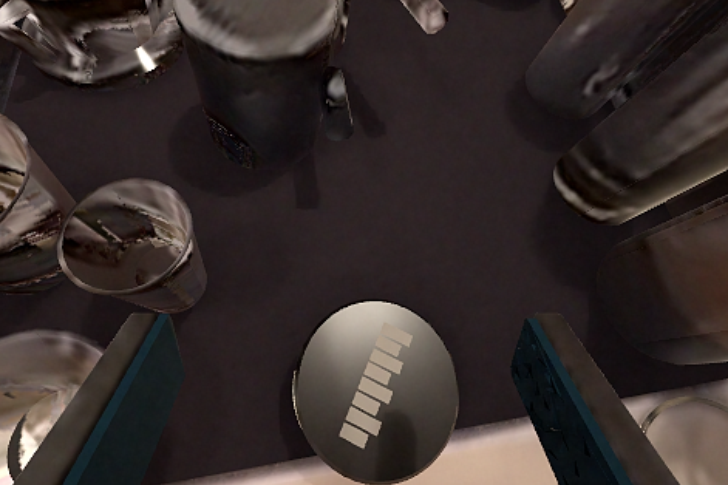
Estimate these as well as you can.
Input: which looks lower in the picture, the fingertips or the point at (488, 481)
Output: the point at (488, 481)
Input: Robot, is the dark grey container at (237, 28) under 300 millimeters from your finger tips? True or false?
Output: true
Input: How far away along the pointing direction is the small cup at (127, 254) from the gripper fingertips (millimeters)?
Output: about 71 millimeters
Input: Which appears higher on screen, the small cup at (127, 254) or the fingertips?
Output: the small cup at (127, 254)
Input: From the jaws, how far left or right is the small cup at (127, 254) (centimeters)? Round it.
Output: 9 centimeters left
